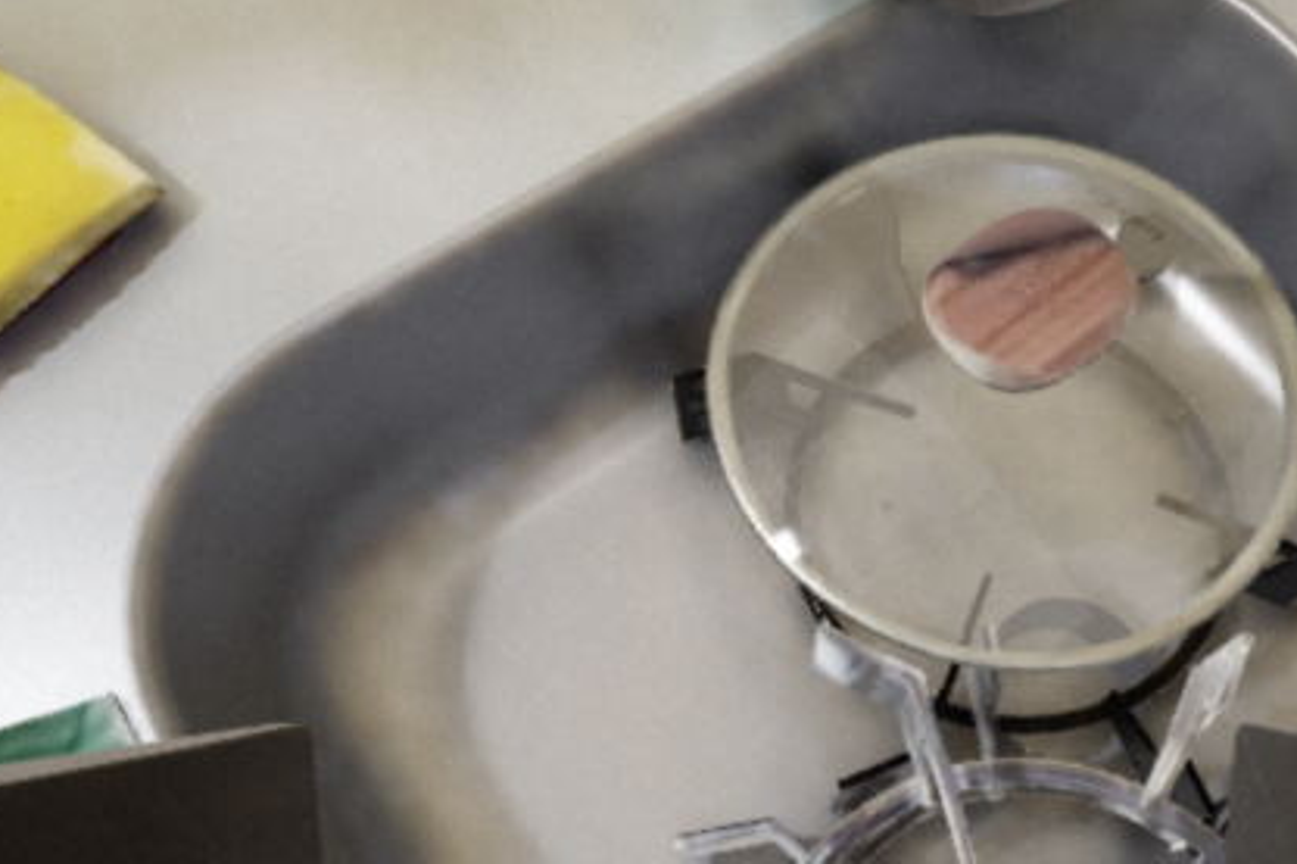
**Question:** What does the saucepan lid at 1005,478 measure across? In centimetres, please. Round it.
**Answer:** Maybe 18 cm.

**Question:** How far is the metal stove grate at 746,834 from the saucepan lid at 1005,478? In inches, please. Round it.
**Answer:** Somewhere around 5 in.

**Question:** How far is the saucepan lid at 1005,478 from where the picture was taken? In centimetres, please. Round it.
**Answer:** Close to 37 cm.

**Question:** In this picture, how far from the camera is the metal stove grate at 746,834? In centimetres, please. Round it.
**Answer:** 34 cm.

